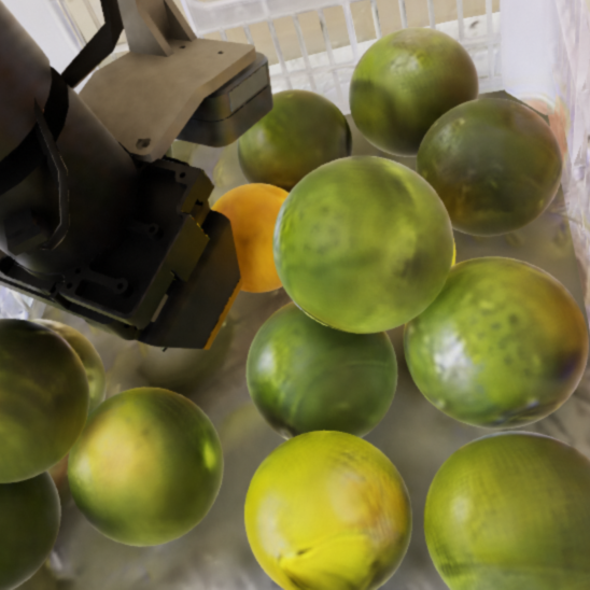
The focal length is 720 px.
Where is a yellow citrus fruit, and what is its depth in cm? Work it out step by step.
Location: (323, 482)
Opposite edges: (244, 510), (412, 510)
Size in pixels = 412 − 244 = 168 px
Physical size ≈ 5.4 cm
Distance = focal length × physical size / size in pixels = 720 × 5.4 / 168 = 23.1 cm
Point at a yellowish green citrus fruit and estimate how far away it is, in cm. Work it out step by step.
Location: (150, 450)
Opposite edges: (111, 539), (182, 395)
Size in pixels = √((182 − 111)² + (539 − 395)²) = 161 px
Physical size ≈ 5.7 cm
Distance = focal length × physical size / size in pixels = 720 × 5.7 / 161 = 25.5 cm
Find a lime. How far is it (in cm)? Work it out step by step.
Location: (491, 140)
Opposite edges: (455, 106), (531, 222)
Size in pixels = √((531 − 455)² + (222 − 106)²) = 139 px
Physical size ≈ 5.8 cm
Distance = focal length × physical size / size in pixels = 720 × 5.8 / 139 = 30.0 cm
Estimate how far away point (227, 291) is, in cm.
30.5
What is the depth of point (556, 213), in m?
0.325
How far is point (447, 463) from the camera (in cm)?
22.6
